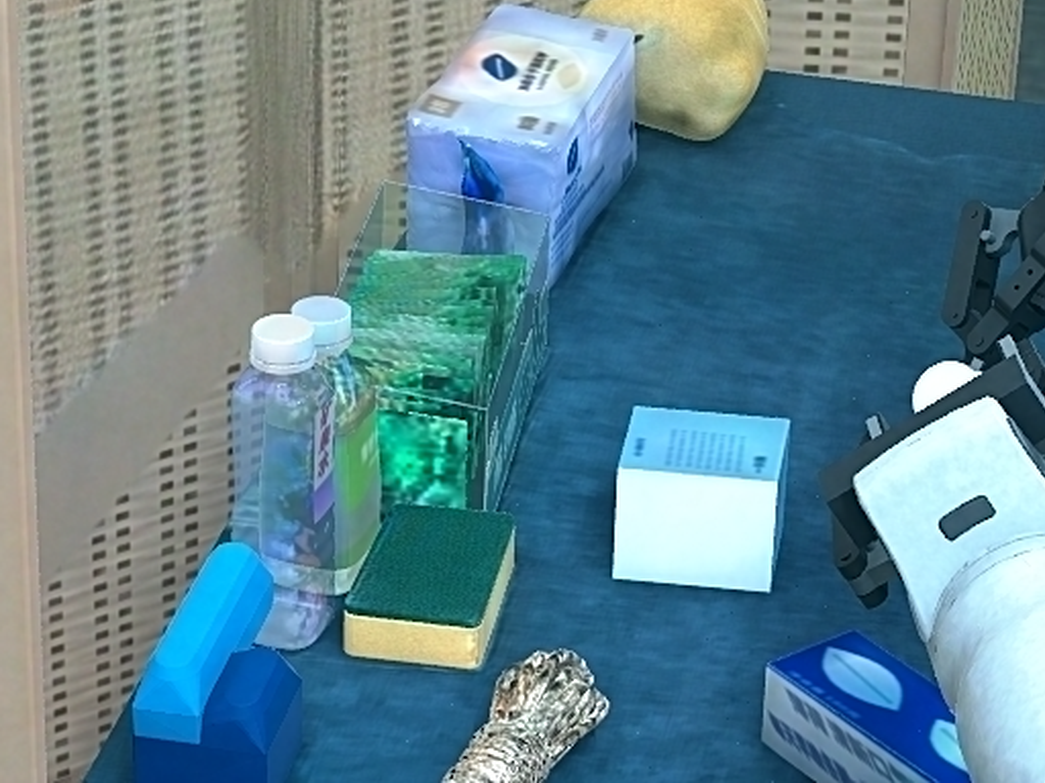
The box located at column 688, row 533 sits 187cm from the camera.
Width-wise, the box located at column 688, row 533 comes in at 9cm.
